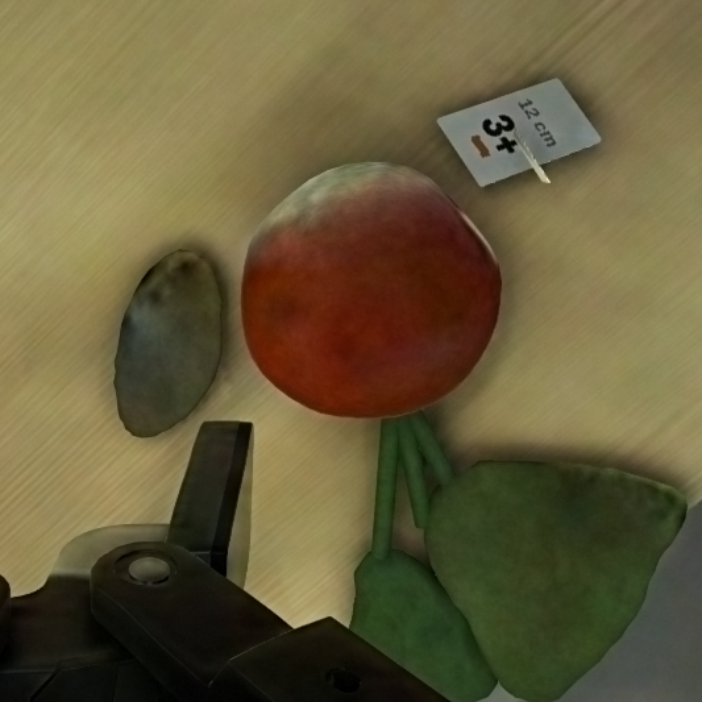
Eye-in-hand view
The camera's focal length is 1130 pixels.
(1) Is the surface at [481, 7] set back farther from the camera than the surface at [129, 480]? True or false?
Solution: false
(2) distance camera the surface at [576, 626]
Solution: 39.2 cm
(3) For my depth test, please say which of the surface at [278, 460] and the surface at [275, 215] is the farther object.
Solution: the surface at [278, 460]
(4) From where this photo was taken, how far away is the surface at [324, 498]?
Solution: 41.7 cm
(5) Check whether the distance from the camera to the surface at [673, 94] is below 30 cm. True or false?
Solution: false
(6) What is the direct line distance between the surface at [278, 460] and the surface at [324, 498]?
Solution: 2.2 cm
